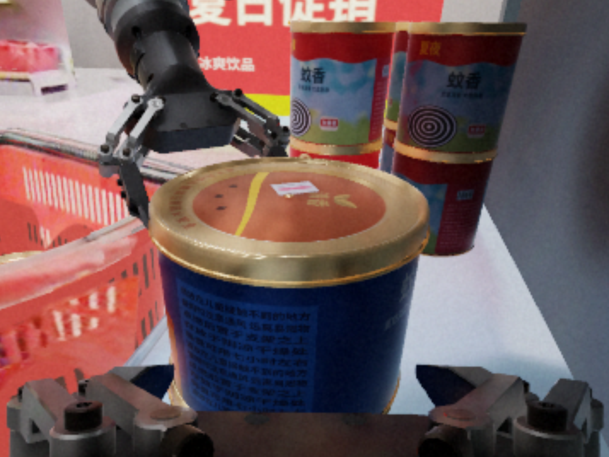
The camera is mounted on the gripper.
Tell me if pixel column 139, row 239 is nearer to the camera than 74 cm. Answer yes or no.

Yes.

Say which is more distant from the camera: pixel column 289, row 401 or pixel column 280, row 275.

Pixel column 289, row 401.

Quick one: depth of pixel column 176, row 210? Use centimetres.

Roughly 20.4 cm.

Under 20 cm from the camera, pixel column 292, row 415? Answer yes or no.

Yes.

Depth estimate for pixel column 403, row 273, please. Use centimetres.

Roughly 19.3 cm.

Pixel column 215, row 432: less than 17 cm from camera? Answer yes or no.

Yes.

